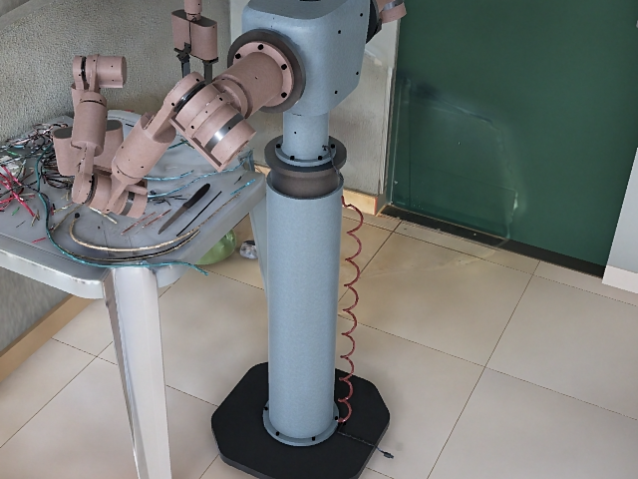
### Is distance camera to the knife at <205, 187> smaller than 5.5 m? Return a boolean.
true

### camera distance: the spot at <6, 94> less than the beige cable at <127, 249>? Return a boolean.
false

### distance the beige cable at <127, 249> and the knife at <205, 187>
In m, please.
roughly 0.30 m

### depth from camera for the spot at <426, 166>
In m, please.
roughly 3.32 m

